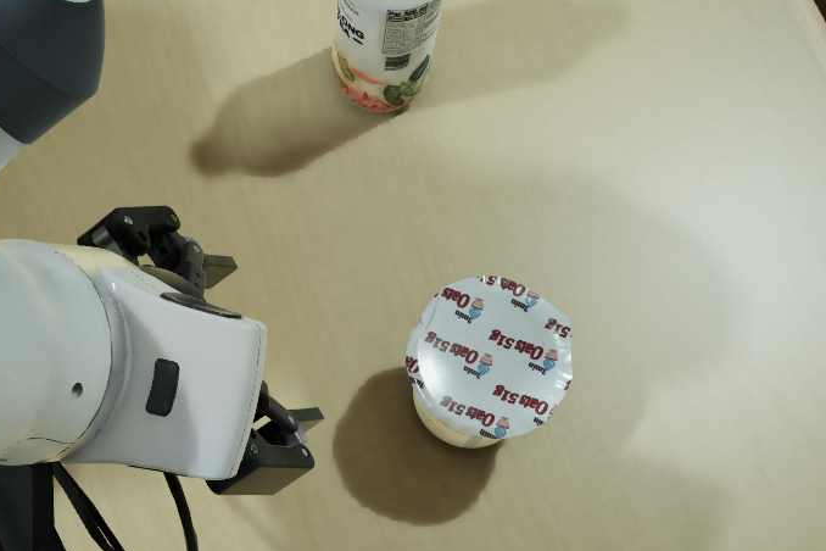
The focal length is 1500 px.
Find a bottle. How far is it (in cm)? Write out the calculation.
Pixel: (397, 70)
Endpoints: (336, 17), (438, 23)
Apparent span = √((438 − 336)² + (23 − 17)²) = 102 px
Physical span ≈ 6.4 cm
Depth = focal length × physical span / apparent span = 1500 × 6.4 / 102 = 94.1 cm
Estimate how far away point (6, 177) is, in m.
0.985
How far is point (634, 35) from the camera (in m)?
1.043
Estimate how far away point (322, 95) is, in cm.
101.6
